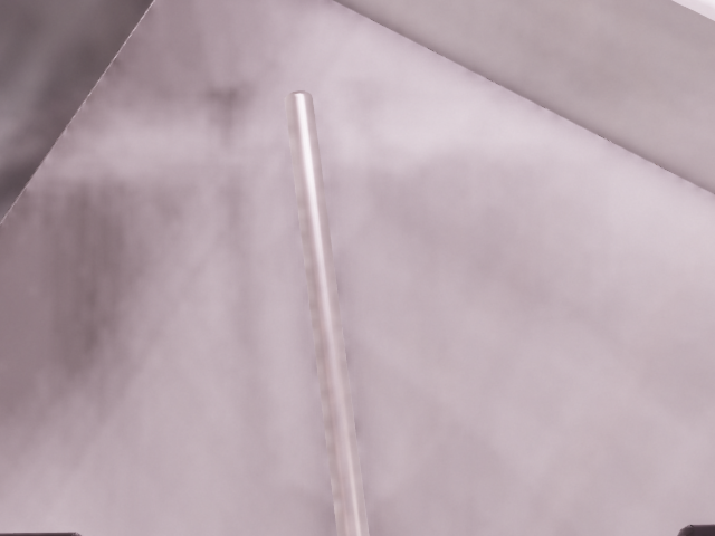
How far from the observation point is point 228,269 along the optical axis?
0.21 metres

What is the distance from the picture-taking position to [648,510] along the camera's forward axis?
0.19 m

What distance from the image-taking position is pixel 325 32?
8.61 inches

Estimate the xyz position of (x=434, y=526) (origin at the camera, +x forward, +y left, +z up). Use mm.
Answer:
(192, -14, -46)

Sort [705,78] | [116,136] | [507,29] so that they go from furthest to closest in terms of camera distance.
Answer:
1. [116,136]
2. [507,29]
3. [705,78]

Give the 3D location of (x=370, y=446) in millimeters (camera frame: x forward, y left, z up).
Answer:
(196, -2, -32)

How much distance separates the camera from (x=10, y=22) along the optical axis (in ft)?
0.35

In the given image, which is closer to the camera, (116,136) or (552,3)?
(552,3)

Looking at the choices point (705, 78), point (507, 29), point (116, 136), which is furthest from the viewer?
point (116, 136)

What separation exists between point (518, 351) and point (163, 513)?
7.0cm

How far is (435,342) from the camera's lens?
20.1cm

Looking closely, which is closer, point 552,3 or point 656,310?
point 552,3

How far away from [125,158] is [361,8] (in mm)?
55

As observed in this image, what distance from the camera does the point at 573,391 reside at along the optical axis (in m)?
0.20

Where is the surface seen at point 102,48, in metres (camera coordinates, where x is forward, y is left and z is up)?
(0.127, 0.030, 0.025)

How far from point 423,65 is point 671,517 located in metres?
0.10

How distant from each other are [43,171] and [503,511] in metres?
0.11

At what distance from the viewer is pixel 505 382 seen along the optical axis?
0.650 feet

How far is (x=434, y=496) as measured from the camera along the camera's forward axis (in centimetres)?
19.3

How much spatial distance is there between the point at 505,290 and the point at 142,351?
2.70 inches

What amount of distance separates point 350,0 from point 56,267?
0.08 m

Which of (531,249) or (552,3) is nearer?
(552,3)

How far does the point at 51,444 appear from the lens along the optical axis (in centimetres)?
20.0
